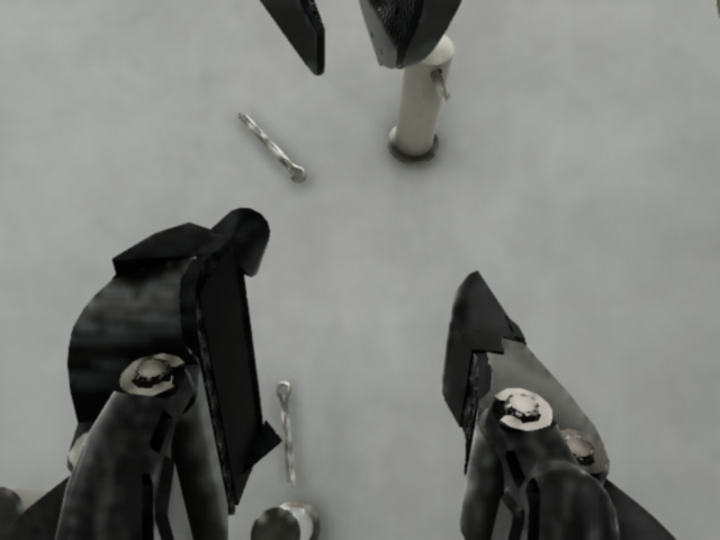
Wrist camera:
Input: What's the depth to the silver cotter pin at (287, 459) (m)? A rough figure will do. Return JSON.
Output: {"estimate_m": 0.21}
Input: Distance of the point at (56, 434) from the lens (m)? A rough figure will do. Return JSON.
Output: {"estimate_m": 0.21}
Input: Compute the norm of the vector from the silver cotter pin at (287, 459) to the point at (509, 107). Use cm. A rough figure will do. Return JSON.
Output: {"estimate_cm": 21}
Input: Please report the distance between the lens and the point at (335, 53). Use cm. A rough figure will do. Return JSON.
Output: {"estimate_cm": 30}
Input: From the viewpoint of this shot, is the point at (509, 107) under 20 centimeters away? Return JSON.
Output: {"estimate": false}
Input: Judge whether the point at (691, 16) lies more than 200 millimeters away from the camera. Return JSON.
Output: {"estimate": true}
